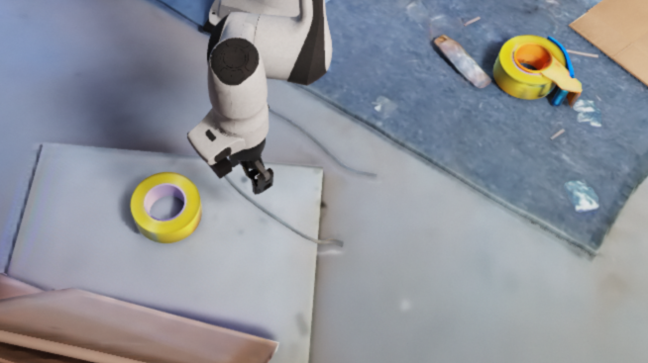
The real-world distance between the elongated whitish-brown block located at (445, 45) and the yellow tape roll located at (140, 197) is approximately 0.74 m.
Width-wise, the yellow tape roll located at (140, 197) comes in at 0.13 m.
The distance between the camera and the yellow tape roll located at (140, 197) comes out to 1.35 m.
